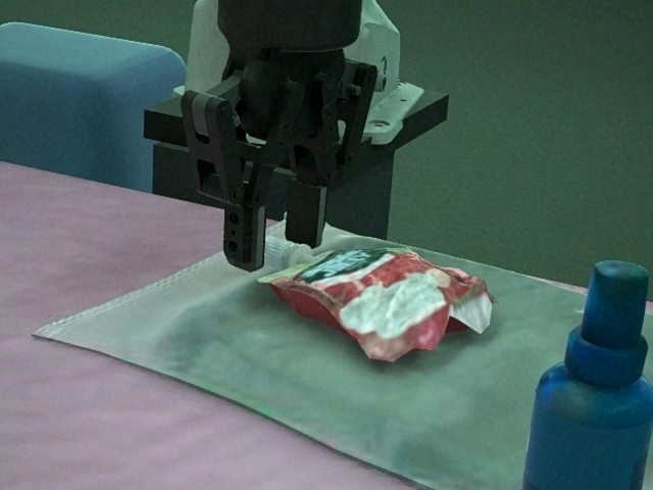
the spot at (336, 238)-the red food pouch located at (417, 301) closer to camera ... red food pouch located at (417, 301)
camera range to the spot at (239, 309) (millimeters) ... 721
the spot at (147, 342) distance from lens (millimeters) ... 696
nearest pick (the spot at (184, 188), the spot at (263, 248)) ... spot at (263, 248)
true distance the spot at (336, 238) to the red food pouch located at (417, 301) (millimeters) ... 172
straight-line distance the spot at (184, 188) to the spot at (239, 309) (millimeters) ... 330
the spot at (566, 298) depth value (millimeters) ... 763
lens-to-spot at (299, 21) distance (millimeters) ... 680
